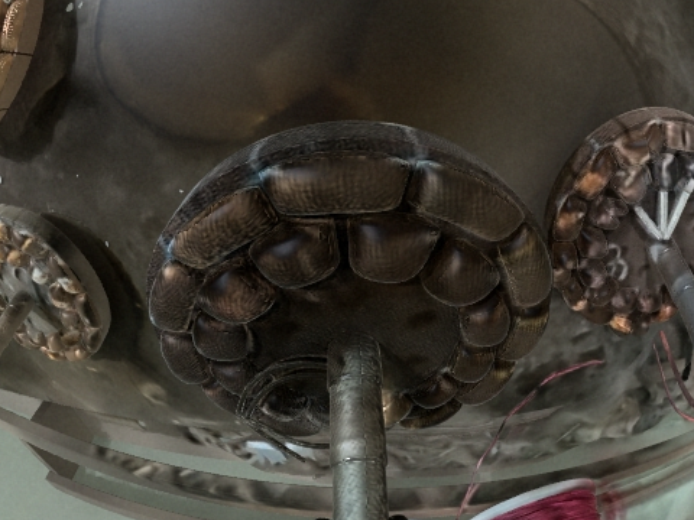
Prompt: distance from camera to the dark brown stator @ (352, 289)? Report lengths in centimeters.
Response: 9.6 cm.

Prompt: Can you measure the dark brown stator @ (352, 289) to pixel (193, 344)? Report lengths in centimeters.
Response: 6.0 cm.

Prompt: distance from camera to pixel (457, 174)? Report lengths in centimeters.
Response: 7.1 cm.

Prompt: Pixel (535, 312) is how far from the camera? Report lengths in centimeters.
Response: 10.2 cm.

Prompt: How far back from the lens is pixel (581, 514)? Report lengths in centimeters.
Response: 16.9 cm.

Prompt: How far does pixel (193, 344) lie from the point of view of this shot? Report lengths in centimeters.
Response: 10.7 cm.

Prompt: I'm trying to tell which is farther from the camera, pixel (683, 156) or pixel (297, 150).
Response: Pixel (683, 156).

